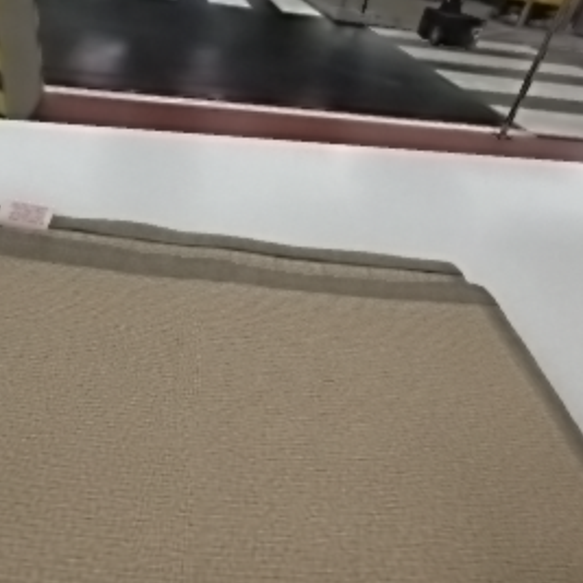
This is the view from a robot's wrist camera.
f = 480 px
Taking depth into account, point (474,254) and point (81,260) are 10.2 inches apart.
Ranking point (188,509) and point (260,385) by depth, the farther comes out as point (260,385).
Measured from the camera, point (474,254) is 14.0 inches away.
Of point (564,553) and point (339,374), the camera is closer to point (564,553).
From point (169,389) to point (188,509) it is 1.9 inches.
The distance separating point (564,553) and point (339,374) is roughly 3.8 inches.
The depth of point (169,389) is 7.9 inches.
